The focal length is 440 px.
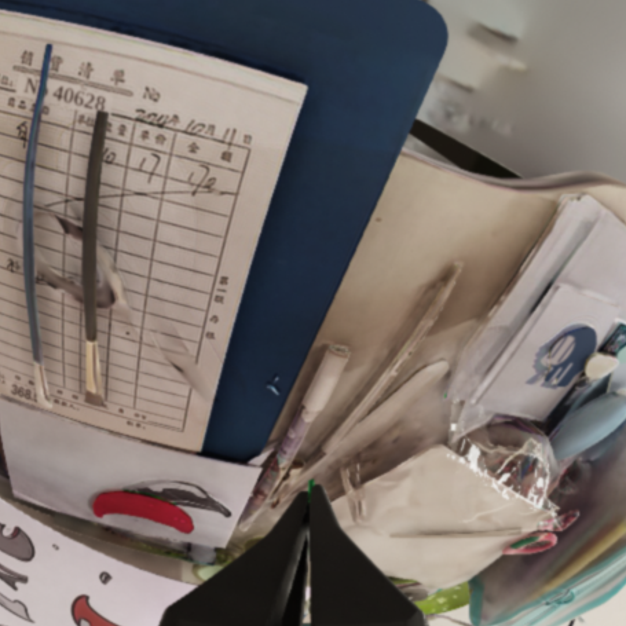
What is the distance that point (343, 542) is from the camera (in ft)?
0.305

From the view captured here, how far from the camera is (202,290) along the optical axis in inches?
6.19

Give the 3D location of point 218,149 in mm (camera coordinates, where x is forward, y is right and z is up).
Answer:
(126, -30, 50)

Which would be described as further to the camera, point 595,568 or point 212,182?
point 595,568

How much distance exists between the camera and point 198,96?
116 mm

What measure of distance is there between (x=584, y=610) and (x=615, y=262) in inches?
10.55

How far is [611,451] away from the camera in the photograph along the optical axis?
0.225 m

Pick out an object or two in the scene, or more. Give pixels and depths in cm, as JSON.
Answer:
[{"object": "white character sheet", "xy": [105, 606], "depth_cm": 19.3}, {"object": "clear stick", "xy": [396, 368], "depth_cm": 19.2}]

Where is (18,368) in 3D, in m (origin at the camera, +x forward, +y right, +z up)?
(0.175, -0.138, -0.031)

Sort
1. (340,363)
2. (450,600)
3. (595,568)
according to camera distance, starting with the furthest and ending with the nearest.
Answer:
1. (450,600)
2. (595,568)
3. (340,363)

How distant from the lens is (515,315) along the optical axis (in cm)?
18.6

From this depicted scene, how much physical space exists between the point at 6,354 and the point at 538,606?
13.84 inches

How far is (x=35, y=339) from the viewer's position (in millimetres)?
160

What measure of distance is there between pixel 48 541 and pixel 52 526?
0.100 metres

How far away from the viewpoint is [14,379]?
0.178 metres

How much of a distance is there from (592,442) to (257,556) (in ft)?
0.733

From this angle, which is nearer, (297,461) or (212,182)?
(212,182)

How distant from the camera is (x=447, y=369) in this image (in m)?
0.200
